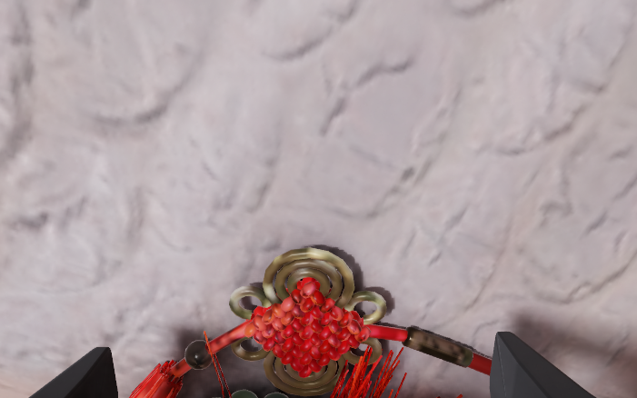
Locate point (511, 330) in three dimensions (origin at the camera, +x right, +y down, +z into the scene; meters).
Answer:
(0.044, 0.030, 0.189)

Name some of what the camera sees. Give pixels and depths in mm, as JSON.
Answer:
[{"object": "red knot tassel charm", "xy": [298, 320], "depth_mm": 178}]

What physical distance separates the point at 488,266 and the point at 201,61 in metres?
0.076

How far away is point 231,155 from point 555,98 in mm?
64

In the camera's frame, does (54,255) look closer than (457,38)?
No

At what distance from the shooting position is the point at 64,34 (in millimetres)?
152

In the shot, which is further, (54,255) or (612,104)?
(54,255)

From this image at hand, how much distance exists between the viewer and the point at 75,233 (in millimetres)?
175

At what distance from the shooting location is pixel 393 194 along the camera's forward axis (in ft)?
0.556

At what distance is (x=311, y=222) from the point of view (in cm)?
17.3

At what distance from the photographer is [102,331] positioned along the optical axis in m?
0.190

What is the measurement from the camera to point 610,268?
17.9 cm

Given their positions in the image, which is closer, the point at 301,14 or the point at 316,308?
the point at 301,14

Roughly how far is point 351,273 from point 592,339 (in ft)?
0.203

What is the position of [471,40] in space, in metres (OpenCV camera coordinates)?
(0.028, -0.029, 0.152)

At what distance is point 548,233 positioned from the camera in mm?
174

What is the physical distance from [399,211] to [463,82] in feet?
0.102

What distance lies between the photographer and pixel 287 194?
6.66 inches
